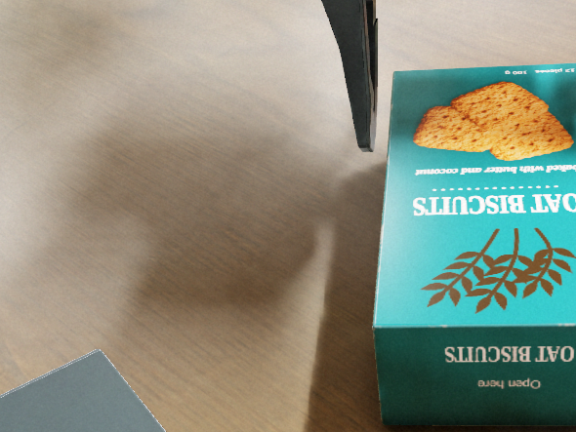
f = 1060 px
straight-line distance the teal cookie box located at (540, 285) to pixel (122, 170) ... 223 mm
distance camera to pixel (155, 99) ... 528 mm
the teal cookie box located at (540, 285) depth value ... 313 mm
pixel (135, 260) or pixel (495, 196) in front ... Pixel (495, 196)
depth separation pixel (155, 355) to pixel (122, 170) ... 106 mm
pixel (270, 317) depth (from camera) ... 378 mm
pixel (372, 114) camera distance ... 378 mm
